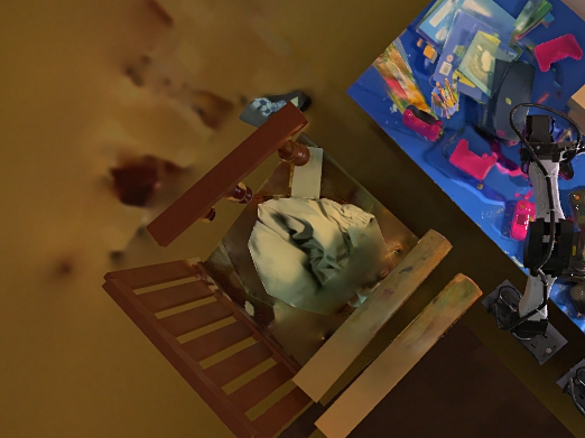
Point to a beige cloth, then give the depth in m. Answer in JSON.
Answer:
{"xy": [294, 250], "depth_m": 2.173}

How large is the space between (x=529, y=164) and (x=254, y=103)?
48.48 inches

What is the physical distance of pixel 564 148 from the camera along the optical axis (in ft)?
5.846

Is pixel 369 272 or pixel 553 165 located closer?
pixel 553 165

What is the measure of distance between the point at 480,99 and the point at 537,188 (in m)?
0.453

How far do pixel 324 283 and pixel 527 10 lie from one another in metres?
0.993

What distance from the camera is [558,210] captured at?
1.565 meters

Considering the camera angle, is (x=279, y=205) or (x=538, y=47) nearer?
(x=538, y=47)

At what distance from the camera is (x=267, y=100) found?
8.602ft

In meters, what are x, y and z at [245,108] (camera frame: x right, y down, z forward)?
(-0.176, -0.421, 2.635)

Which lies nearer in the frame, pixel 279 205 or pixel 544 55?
pixel 544 55

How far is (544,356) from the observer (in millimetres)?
1884

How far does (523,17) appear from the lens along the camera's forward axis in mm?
1989

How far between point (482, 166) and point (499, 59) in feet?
1.011

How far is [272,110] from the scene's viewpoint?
261.6 cm

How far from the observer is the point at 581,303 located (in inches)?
73.80

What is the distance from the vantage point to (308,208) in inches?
87.15

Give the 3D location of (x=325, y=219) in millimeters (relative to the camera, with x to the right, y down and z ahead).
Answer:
(103, 0, 2181)
